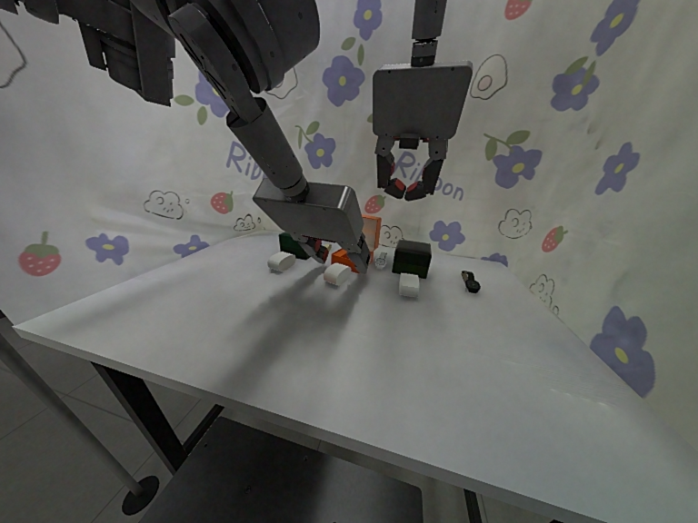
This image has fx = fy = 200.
What's the z-distance of the point at (275, 364) from the camera (mm)? Digits only. Answer: 317
What's the z-distance of the point at (471, 473) from the camera (mm)? Digits only. Answer: 213
What's the z-distance of the point at (201, 324) from the camera (mm)? Digits only. Answer: 386
What's the z-distance of the point at (357, 233) from the camera (mm)? Digits only. Answer: 365
What's the z-distance of the point at (480, 322) from the camera (mm)? Digits only. Answer: 426
What's the z-distance of the point at (269, 169) from the camera (mm)? Digits only. Answer: 251
